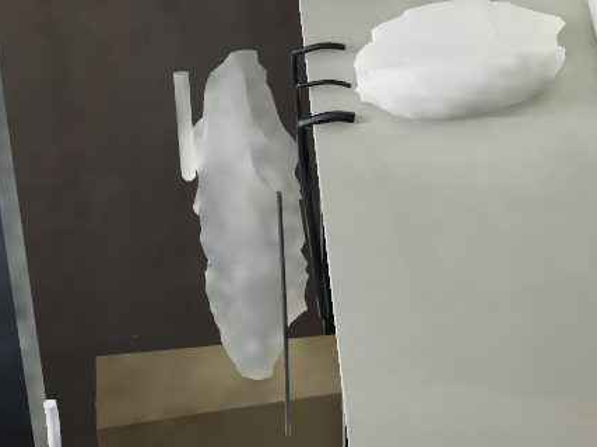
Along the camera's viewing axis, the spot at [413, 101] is 1.74 m out.
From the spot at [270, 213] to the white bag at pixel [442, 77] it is 0.32 m.
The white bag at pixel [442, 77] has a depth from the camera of 1.73 m.
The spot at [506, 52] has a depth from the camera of 1.74 m.
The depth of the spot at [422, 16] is 1.79 m.
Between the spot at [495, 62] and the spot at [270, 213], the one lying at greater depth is the spot at [270, 213].
